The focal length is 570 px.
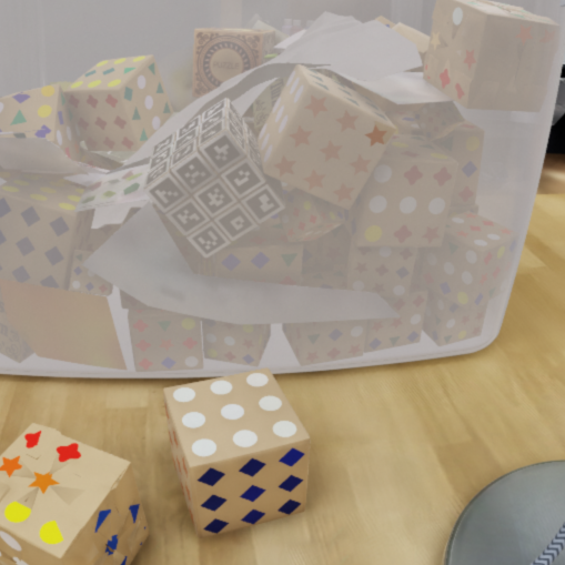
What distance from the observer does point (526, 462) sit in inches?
11.85

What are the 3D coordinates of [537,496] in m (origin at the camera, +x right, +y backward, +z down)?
(0.129, -0.263, 0.113)

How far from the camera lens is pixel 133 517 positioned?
9.43 inches

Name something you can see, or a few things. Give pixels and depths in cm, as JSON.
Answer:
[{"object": "wooden cube", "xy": [76, 531], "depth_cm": 19.6}]

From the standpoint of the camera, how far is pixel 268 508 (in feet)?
0.867

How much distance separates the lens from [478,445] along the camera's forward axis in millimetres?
316

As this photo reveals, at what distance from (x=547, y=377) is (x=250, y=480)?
23.1 cm

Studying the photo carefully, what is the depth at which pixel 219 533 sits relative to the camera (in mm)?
262

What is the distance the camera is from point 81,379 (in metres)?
0.361

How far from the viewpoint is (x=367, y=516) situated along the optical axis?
27.4cm

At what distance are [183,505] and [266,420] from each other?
2.77 inches

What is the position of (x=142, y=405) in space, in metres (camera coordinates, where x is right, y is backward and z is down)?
(-0.086, -0.343, 0.077)

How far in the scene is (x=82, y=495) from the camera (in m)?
0.213

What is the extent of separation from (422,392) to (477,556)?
137 mm
